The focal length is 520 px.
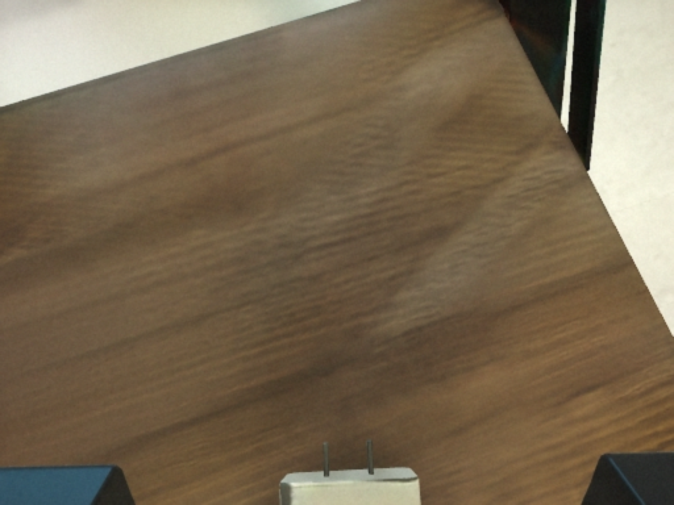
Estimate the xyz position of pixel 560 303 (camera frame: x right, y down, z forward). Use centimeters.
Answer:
(8.3, 1.9, 19.5)

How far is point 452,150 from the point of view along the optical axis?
213 mm

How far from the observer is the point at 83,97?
22.2 cm

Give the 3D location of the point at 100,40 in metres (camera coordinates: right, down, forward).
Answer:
(-0.480, -0.432, 1.066)

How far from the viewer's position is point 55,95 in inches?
8.75

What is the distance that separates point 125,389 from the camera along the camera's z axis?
7.42 inches

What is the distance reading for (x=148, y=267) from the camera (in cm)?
20.1

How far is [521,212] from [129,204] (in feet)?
0.508

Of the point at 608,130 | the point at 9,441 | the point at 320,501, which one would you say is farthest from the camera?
the point at 608,130

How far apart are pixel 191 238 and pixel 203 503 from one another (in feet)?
0.311

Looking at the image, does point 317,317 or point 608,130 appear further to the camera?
point 608,130

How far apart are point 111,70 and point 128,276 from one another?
996 millimetres

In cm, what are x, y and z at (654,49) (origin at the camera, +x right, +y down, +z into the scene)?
(63.3, -40.5, 104.5)

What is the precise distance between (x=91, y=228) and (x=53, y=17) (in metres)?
1.111

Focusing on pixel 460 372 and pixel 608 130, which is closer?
pixel 460 372

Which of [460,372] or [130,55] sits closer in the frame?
[460,372]

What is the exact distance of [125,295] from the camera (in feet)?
0.650

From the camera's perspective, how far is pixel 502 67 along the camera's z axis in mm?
223

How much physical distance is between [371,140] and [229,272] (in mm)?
79

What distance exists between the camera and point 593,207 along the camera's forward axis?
0.205 m

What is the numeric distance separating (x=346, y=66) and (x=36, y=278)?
15.1 centimetres

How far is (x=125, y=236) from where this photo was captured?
20.5 centimetres

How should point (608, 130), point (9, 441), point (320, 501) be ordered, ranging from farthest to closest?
point (608, 130)
point (9, 441)
point (320, 501)
